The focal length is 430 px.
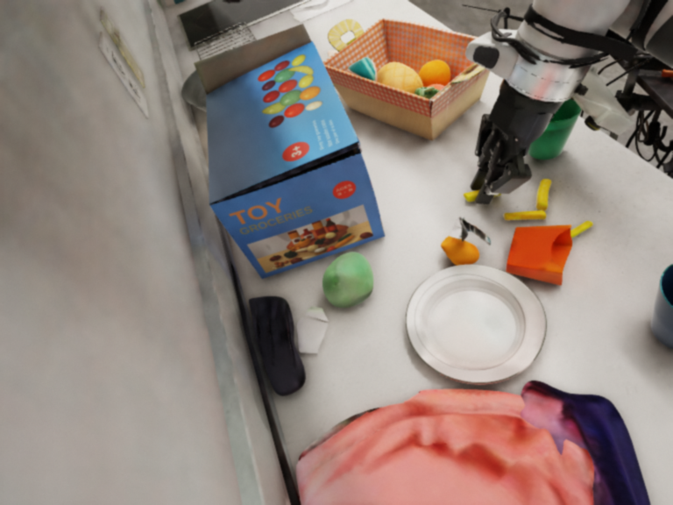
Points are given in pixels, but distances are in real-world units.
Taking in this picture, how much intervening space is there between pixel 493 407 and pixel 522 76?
1.176ft

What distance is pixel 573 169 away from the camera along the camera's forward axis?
63.9 cm

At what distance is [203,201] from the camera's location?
2.313 feet

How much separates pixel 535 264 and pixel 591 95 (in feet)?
0.67

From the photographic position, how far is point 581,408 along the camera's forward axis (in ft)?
1.41

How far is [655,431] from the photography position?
1.370 feet

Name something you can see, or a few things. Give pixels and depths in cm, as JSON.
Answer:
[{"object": "plate", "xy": [487, 329], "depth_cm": 51.7}, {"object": "orange toy", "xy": [460, 252], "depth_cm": 55.2}, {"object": "green toy", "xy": [353, 269], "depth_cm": 54.5}, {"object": "pink purple cloth", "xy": [624, 483], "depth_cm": 38.3}]

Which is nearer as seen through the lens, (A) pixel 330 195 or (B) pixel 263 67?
(A) pixel 330 195

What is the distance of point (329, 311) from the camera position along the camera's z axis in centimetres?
58.7

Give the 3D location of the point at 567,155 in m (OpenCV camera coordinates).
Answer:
(0.353, -0.148, 0.658)

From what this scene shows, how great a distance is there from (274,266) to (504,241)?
326mm

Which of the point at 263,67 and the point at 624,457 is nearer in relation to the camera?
the point at 624,457

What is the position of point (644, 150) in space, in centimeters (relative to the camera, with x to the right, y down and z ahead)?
(124.6, -41.3, 174.0)

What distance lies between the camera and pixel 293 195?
54.1 cm

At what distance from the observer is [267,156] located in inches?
21.33

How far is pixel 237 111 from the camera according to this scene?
2.065 ft

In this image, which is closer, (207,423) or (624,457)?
(207,423)

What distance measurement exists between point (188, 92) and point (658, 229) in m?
0.96
